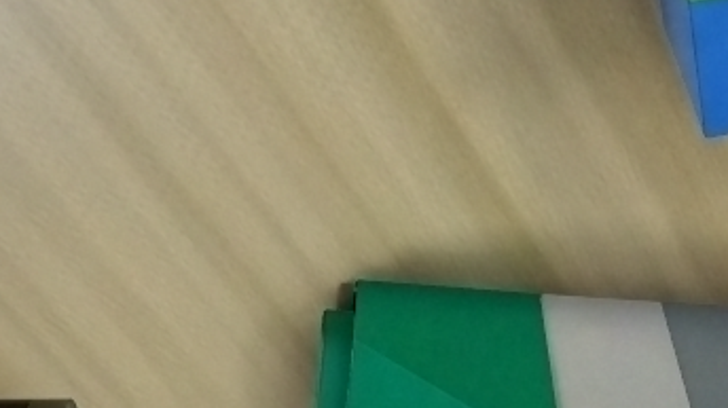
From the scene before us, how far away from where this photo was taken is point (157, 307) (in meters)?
0.25

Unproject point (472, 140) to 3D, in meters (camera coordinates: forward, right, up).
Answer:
(0.231, 0.016, 0.009)

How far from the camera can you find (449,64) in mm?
224

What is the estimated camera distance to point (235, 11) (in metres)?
0.22

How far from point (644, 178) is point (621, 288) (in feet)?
0.07

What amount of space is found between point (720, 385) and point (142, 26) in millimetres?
98

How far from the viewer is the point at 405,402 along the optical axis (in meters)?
0.23

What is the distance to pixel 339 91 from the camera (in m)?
0.23

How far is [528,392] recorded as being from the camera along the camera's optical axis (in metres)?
0.22

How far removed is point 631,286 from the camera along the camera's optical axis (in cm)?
24.6

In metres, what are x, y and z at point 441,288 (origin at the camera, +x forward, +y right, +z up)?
(0.244, 0.012, -0.013)

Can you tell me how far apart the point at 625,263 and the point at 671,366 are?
0.064ft

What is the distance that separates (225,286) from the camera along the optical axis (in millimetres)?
245

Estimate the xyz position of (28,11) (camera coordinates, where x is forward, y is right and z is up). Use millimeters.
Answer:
(220, -46, 27)

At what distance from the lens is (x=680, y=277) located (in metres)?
0.24
